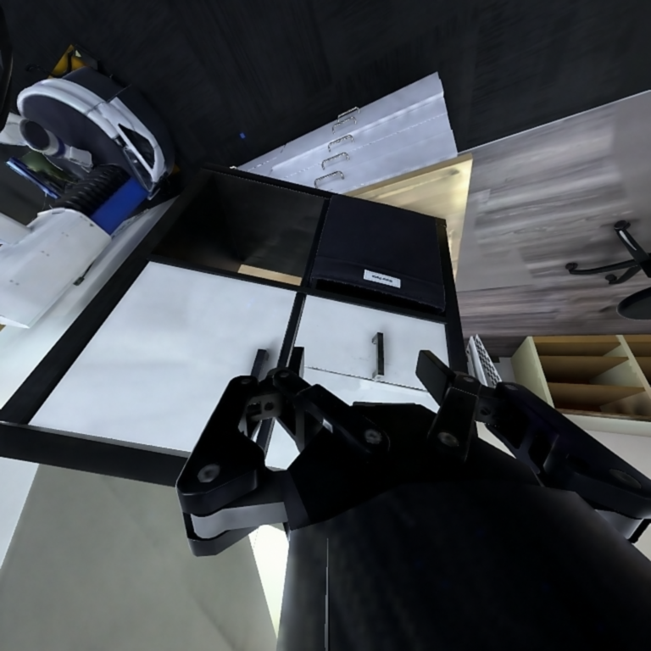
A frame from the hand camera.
<question>How far is the counter drawer at 344,147 from me, looking through this camera?</question>
<answer>Roughly 875mm from the viewpoint.</answer>
<question>Can you estimate how far the counter drawer at 344,147 is from the spot at 220,459?</question>
<answer>Roughly 1123mm in a straight line.</answer>
<question>Work out how far the spot at 159,290 is from the camera's viewpoint.</question>
<answer>438mm from the camera.</answer>
<question>quick q: the spot at 562,185 under 2500mm from the cam? Write 1 for yes and 0 for no.</question>
<answer>1</answer>
<question>Would the spot at 63,363 be more than 700mm from the camera in this shot? Write 1 for yes and 0 for no.</question>
<answer>0</answer>
